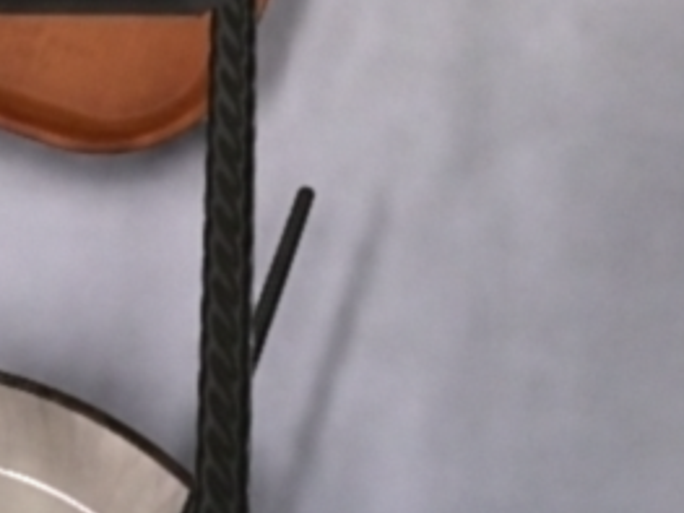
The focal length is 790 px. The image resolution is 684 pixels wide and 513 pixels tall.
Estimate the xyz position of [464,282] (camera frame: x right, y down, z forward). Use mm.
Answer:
(29, 5, 188)

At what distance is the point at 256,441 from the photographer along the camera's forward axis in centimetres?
18.6

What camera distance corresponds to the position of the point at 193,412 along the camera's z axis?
186mm

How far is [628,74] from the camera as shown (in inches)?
7.53

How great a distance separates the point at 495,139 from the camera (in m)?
0.190

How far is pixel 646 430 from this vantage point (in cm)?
18.7

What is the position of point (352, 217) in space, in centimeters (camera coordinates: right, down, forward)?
(0.3, -1.0, 18.9)

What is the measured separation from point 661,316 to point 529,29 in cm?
7.6

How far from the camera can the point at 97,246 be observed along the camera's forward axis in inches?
7.40

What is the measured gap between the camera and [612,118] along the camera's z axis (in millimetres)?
191

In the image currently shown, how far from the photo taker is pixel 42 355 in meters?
0.187

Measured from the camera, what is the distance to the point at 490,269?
0.189 metres

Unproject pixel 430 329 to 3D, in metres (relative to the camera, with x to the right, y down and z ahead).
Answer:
(0.021, 0.016, 0.188)
